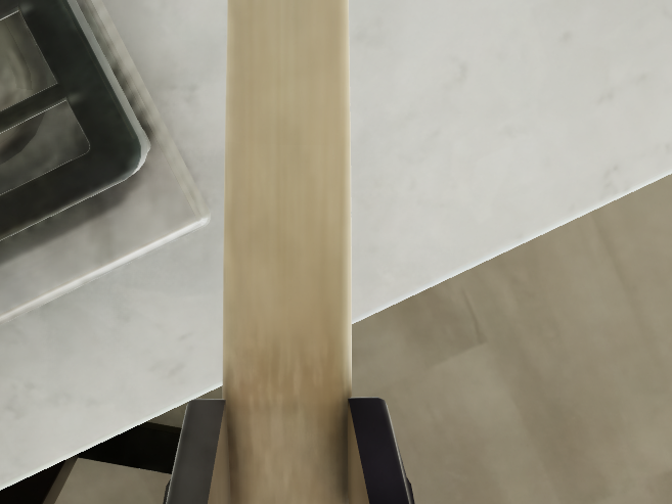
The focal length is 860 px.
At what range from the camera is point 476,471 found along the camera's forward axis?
143.1 centimetres

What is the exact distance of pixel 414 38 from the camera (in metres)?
0.346

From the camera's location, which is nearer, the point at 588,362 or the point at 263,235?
the point at 263,235

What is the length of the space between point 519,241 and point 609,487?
47.40 inches

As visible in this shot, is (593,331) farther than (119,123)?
Yes

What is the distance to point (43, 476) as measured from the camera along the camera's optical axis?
1.122 metres

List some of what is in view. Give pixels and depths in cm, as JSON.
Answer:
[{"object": "wooden utensil", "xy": [288, 2], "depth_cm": 14.1}]

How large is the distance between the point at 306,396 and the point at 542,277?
49.05 inches

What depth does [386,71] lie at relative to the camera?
0.349 meters

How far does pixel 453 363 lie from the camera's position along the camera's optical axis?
1.385m

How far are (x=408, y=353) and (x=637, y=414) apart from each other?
38.5 centimetres

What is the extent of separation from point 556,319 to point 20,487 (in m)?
0.822

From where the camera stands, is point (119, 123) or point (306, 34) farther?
point (119, 123)

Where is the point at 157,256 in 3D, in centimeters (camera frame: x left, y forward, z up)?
(7.6, 36.2, -0.2)

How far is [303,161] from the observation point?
0.147m

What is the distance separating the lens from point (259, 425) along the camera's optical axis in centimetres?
15.8

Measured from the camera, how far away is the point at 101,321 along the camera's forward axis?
0.367m

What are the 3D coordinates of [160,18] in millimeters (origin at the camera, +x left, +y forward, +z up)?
(71, 339, 94)
